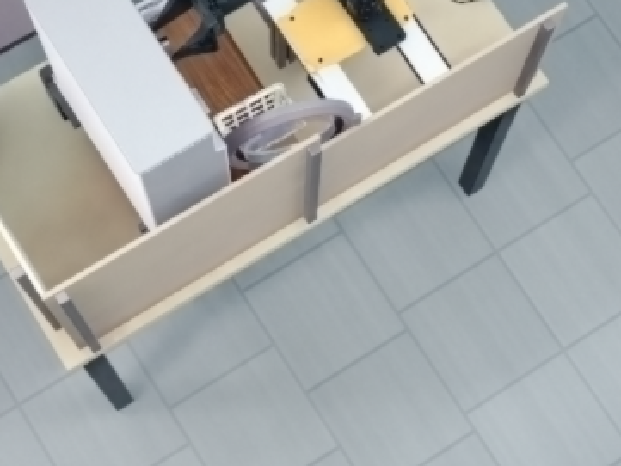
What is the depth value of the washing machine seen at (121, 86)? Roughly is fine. 2.2 m
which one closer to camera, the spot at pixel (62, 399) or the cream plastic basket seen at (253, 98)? The cream plastic basket seen at (253, 98)
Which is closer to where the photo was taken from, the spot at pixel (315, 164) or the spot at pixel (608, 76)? The spot at pixel (315, 164)
